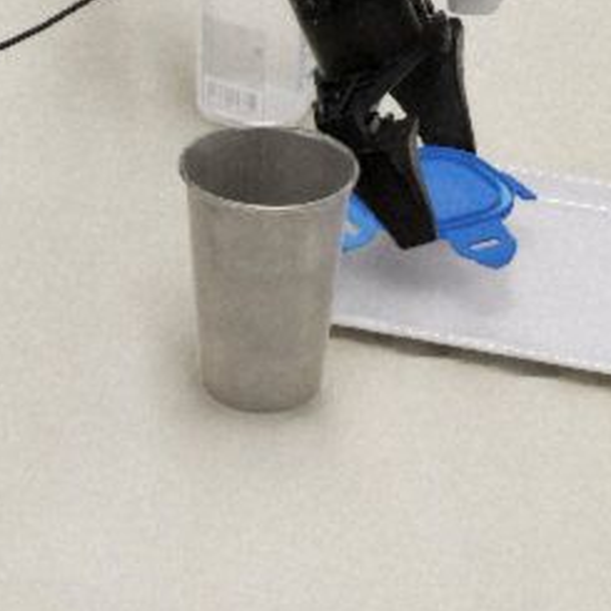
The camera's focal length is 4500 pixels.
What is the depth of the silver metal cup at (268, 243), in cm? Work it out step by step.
True size: about 14.3 cm
Edge pixels: (268, 122), (268, 413)
Size in the image = 413 - 122 = 291 px
Distance from the camera = focal length * true size / size in the image = 4500 * 14.3 / 291 = 221.1 cm
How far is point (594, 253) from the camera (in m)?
2.372
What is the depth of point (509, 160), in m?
2.468
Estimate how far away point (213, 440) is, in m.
2.206
